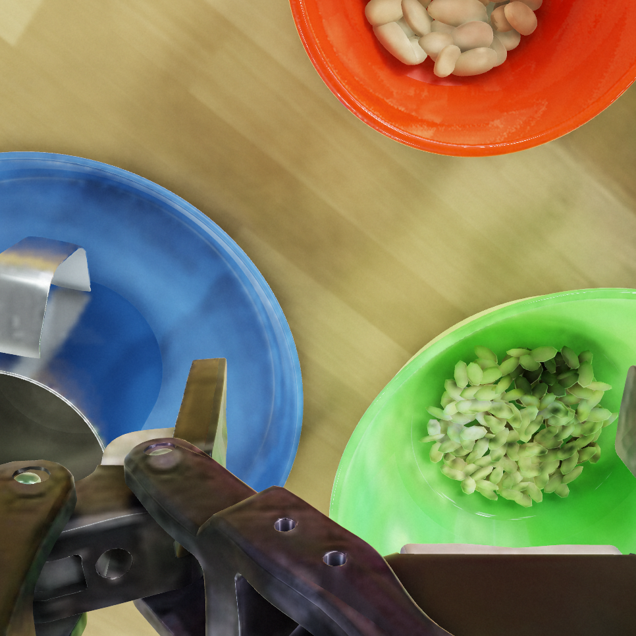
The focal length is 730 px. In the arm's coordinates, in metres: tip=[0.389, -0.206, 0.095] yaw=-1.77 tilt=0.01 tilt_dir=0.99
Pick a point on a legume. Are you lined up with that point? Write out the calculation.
Legume: at (468, 6)
Where the gripper would land: (370, 247)
Offset right in the image ≈ 0.027 m
Offset up in the image ≈ 0.085 m
Image right, in the arm's axes = (cos(yaw), sin(yaw)) = (cos(-1.77), sin(-1.77)) = (-0.198, -0.980)
Image up, in the arm's axes = (-sin(yaw), cos(yaw)) = (0.980, -0.198)
Move = offset right * image right + offset up * image up = 0.027 * (-0.198, -0.980) + 0.085 * (0.980, -0.198) = (0.078, -0.043) m
Goal = tip + move = (0.389, -0.206) + (0.078, -0.043) = (0.467, -0.249) m
Distance to move = sqrt(0.078^2 + (-0.043)^2) = 0.089 m
Lined up (within 0.02 m)? 0.089 >= 0.02, so no
